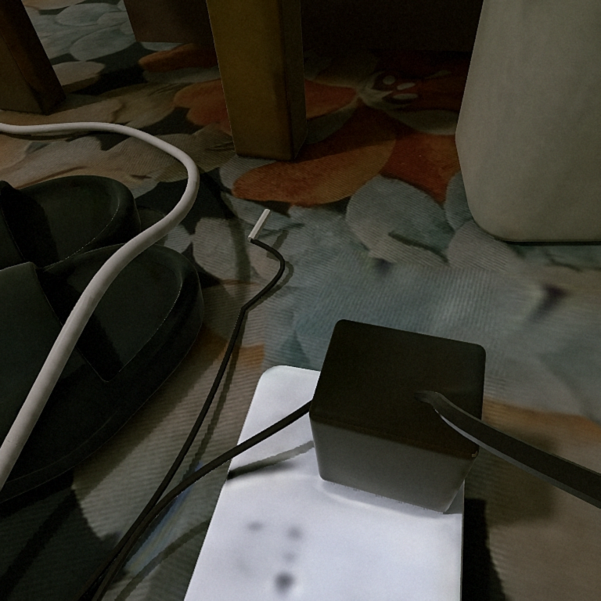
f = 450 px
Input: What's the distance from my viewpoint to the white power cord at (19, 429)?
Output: In this image, the depth of the white power cord at (19, 429) is roughly 0.172m.
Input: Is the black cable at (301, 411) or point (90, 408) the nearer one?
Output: Checking the black cable at (301, 411) against point (90, 408), the one with less depth is the black cable at (301, 411).
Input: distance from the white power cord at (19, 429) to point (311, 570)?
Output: The distance from the white power cord at (19, 429) to point (311, 570) is 0.121m.
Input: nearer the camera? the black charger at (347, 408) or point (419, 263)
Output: Comparing the black charger at (347, 408) and point (419, 263), the smaller distance from the camera belongs to the black charger at (347, 408).
